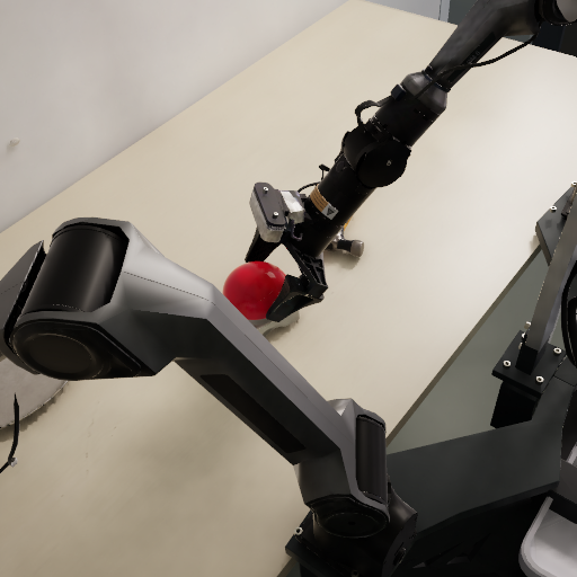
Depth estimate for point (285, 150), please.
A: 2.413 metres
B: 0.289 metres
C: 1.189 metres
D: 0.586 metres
C
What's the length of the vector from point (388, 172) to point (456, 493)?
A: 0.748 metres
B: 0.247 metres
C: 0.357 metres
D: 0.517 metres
C
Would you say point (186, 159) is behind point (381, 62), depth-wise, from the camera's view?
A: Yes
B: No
B
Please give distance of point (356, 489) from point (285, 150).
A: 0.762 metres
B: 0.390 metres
A
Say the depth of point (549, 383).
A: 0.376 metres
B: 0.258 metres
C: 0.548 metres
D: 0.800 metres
D
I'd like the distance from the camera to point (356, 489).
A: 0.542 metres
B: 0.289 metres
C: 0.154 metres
A
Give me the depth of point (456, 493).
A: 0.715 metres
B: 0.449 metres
A
